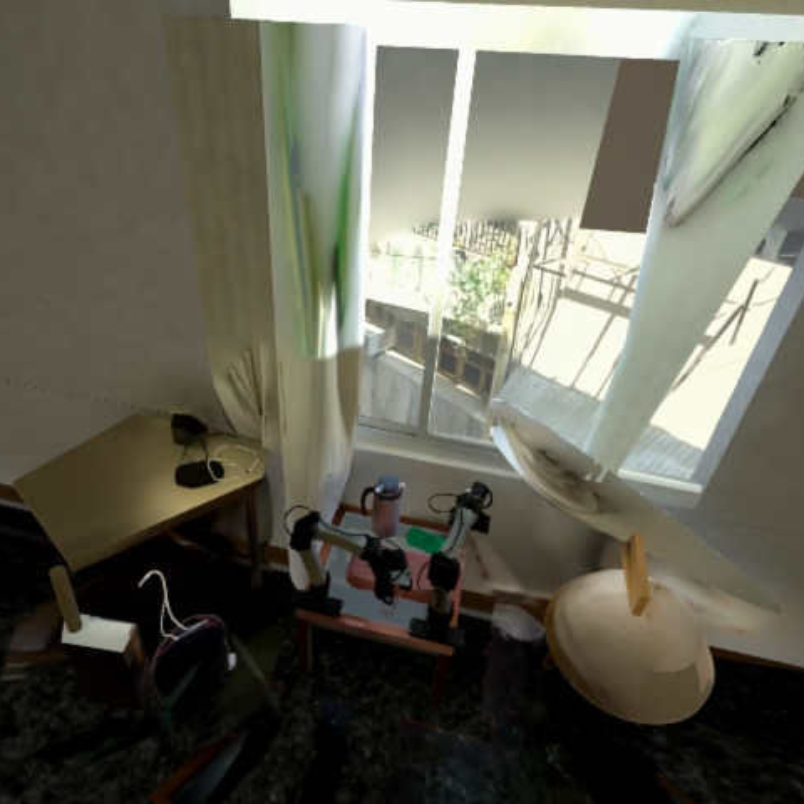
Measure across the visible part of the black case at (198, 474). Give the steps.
Actual span ≈ 19.4 cm
Edges: (174, 479), (224, 470)
Apparent span = √((224 − 174)² + (479 − 470)²) = 51 px
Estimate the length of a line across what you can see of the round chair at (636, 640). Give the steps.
Actual span ≈ 53.6 cm
Edges: (571, 683), (689, 606)
Apparent span = √((689 − 571)² + (683 − 606)²) = 141 px
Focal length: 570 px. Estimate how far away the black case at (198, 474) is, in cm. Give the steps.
Depth = focal length × actual span ÷ apparent span = 570 × 19.4 ÷ 51 = 216.8 cm
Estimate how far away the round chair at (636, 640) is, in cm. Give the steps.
Depth = focal length × actual span ÷ apparent span = 570 × 53.6 ÷ 141 = 216.7 cm
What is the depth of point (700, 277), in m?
1.629
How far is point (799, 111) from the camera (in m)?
1.383
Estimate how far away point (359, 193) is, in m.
1.730
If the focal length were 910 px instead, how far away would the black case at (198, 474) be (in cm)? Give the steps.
Depth = focal length × actual span ÷ apparent span = 910 × 19.4 ÷ 51 = 346.2 cm
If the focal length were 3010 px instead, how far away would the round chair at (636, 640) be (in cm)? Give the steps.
Depth = focal length × actual span ÷ apparent span = 3010 × 53.6 ÷ 141 = 1144.2 cm
